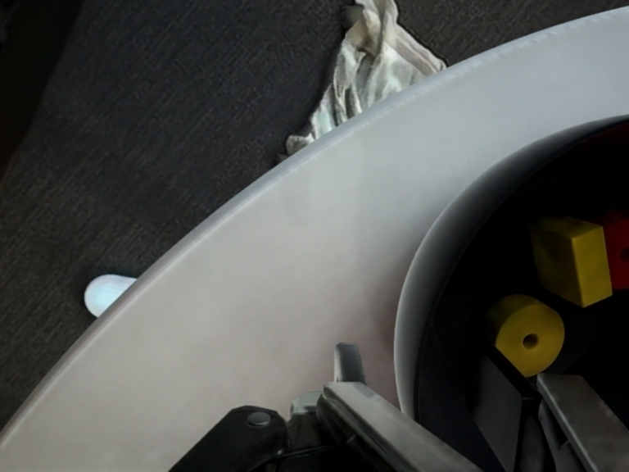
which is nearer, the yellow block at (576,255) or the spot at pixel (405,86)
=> the yellow block at (576,255)
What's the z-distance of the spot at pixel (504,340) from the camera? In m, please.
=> approx. 0.238 m
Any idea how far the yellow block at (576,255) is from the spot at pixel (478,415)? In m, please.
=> approx. 0.095 m
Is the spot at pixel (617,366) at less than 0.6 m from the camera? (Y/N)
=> Y
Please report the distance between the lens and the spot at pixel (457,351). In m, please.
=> approx. 0.251 m
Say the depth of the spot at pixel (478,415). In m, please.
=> approx. 0.158 m
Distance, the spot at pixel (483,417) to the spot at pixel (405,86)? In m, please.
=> approx. 0.886 m
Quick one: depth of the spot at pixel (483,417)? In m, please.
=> approx. 0.154 m
